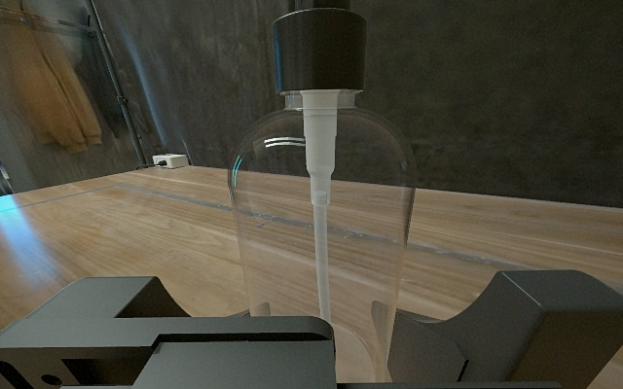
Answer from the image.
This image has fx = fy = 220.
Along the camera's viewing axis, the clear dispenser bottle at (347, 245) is 6.0 cm out.
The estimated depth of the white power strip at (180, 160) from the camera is 89.9 cm.
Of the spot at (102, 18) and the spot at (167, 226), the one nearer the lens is the spot at (167, 226).
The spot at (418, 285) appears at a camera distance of 22.1 cm.
